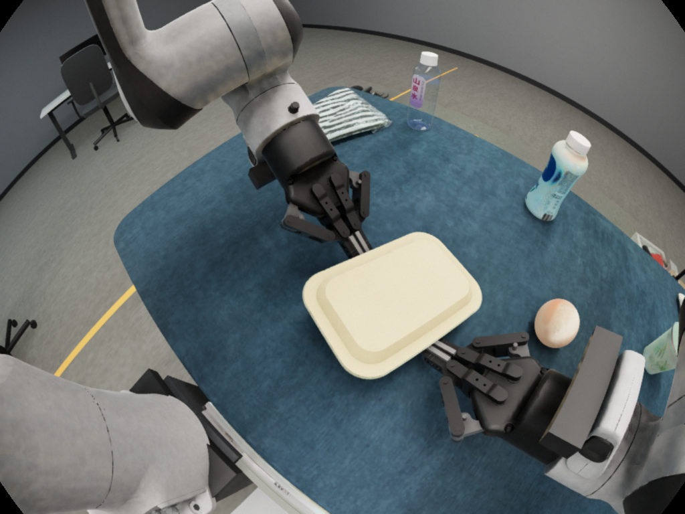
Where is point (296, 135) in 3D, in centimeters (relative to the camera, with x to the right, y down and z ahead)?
(-4.7, -12.6, 27.2)

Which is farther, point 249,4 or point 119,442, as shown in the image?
point 249,4

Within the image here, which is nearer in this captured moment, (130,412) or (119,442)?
(119,442)

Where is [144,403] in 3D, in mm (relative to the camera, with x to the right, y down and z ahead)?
(-196, 145, 204)

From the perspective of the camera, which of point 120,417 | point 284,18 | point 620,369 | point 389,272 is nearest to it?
point 620,369

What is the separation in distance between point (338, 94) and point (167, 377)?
709mm

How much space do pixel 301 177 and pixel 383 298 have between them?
15.6 cm

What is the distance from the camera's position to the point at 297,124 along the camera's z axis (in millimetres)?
271

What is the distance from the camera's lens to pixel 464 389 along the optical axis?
228 millimetres

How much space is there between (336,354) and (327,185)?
0.596ft

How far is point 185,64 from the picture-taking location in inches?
6.44

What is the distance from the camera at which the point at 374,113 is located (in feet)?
1.907

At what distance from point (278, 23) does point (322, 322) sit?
0.907 ft

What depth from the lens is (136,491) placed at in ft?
0.414

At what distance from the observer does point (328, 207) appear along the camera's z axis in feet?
0.996

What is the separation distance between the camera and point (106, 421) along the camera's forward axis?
131 mm

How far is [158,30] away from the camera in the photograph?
14.8 cm
